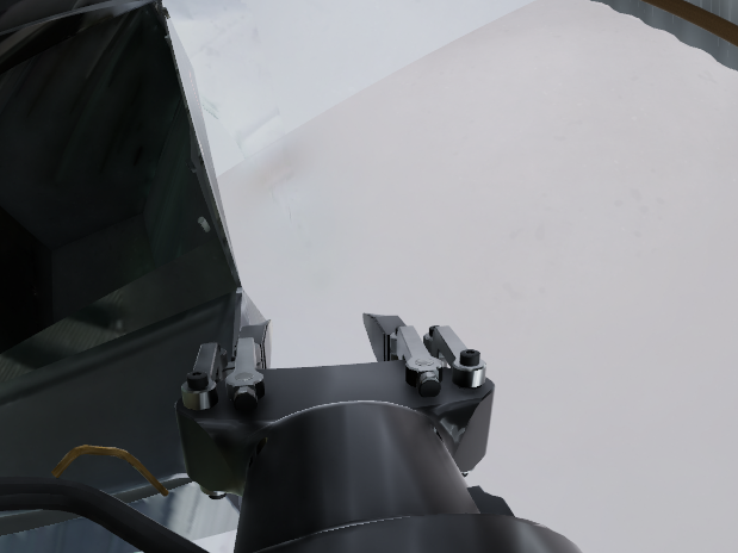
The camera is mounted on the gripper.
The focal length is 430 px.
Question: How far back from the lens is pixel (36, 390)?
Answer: 252 mm

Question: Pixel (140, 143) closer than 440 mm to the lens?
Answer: No

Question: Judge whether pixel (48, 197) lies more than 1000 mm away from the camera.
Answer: No

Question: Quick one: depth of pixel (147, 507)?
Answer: 169 mm

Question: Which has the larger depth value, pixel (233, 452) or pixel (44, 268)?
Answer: Pixel (44, 268)

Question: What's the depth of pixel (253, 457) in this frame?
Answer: 91 mm

